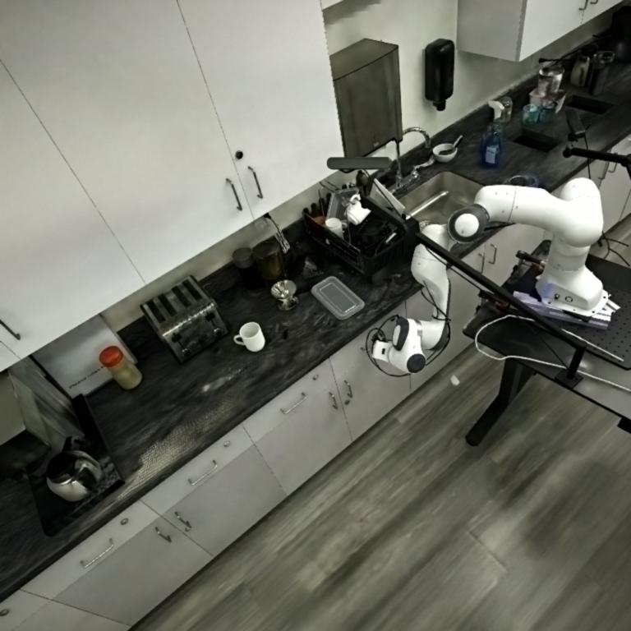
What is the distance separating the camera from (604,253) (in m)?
2.897

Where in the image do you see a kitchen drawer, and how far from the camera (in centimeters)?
(189,476), 158.2 centimeters

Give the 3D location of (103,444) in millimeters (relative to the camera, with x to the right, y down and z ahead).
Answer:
(-720, 439, 1550)

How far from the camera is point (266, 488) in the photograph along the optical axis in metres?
1.962

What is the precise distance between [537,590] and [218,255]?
186.1 cm

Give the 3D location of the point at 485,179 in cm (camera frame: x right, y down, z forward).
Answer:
(81.5, -65.0, 218.5)

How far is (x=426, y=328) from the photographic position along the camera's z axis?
1532 mm

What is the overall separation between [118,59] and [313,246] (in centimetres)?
116.6

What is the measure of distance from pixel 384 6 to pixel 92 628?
2621 mm

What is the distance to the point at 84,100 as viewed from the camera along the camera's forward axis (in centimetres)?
104.9

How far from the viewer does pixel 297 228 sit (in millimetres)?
2078

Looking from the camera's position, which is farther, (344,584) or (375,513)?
(375,513)

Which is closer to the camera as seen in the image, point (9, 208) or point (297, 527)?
point (9, 208)

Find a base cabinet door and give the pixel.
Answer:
[122,576]

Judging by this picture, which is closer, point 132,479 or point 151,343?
point 132,479

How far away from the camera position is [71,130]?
1064mm

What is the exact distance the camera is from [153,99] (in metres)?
1.136

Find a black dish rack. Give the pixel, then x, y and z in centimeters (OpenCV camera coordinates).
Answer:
[371,270], at (21.9, -17.5, 178.2)

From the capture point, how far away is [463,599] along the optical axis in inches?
72.33

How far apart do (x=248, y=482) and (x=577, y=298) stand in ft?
4.562
